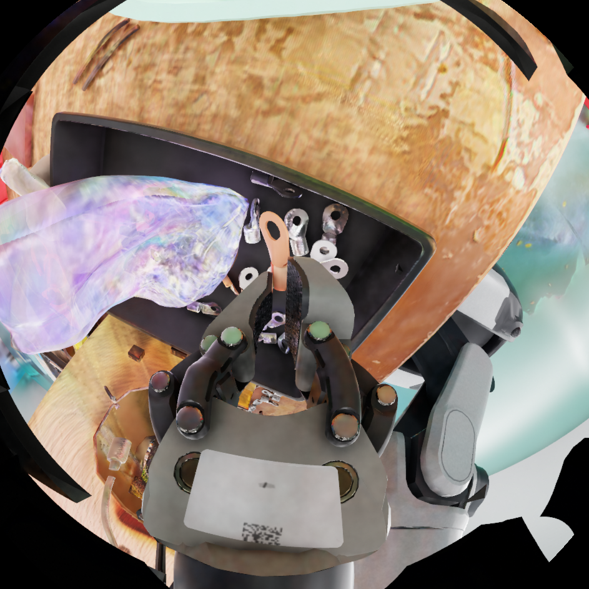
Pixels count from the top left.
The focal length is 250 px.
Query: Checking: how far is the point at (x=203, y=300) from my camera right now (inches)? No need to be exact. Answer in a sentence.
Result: The distance between the camera and the point at (x=203, y=300) comes out to 12 in.
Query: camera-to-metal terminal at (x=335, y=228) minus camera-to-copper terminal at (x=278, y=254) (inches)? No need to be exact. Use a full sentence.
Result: Seen from the camera, the metal terminal at (x=335, y=228) lies further off than the copper terminal at (x=278, y=254) by about 4 in.
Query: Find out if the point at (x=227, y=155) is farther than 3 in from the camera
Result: yep
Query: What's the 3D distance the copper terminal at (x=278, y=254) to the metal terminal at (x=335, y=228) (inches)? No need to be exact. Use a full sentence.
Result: The vector from the copper terminal at (x=278, y=254) to the metal terminal at (x=335, y=228) has a length of 5 in.
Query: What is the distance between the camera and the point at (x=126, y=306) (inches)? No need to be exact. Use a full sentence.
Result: From where the picture was taken, the point at (x=126, y=306) is about 11 in away.
